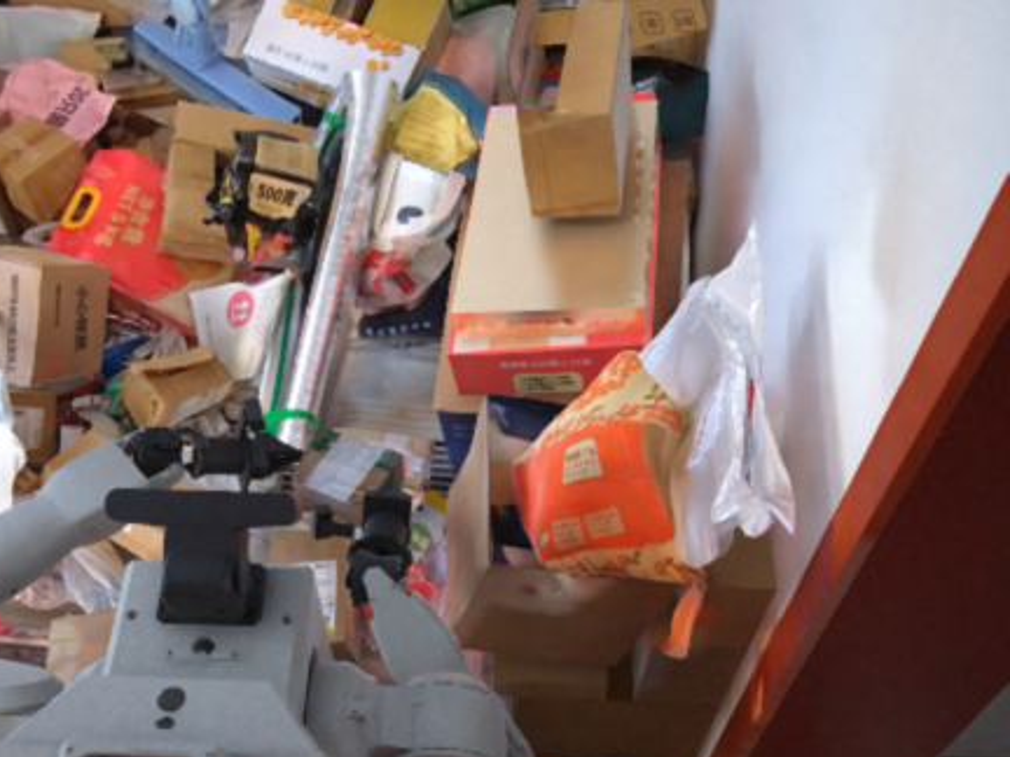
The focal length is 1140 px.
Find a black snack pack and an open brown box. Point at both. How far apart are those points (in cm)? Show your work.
Black snack pack: at (286, 188), depth ≈ 196.1 cm
Open brown box: at (590, 38), depth ≈ 165.6 cm
Difference in the image plane ≈ 49.8 cm
Depth difference = 196.1 − 165.6 = 30.5 cm
Total distance = √(difference in the image plane² + depth difference²) = √(49.8² + 30.5²) = 58.4 cm
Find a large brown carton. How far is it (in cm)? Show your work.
Location: (24, 290)
Edge pixels: (13, 382), (30, 248)
Apparent size = √((30 − 13)² + (382 − 248)²) = 135 px
Actual size ≈ 24.2 cm
Distance from the camera = focal length × actual size / apparent size = 1140 × 24.2 / 135 = 204.4 cm
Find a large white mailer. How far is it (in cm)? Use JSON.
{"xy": [725, 452], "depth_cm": 128.0}
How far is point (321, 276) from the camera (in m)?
2.007
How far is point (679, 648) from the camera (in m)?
1.446
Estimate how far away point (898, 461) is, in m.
1.038
